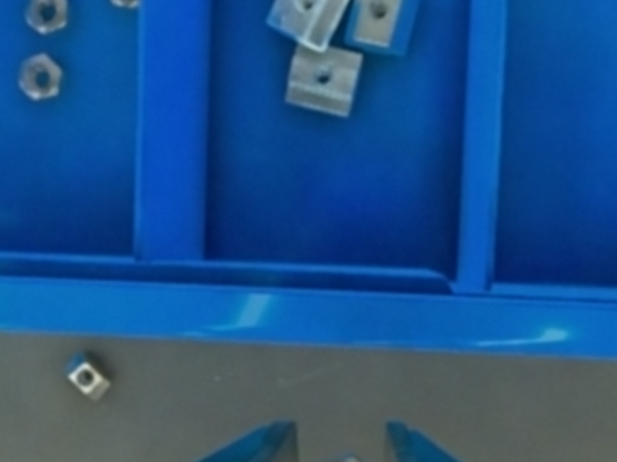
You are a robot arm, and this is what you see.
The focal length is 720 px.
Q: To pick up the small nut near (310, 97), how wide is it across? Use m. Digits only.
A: 0.02
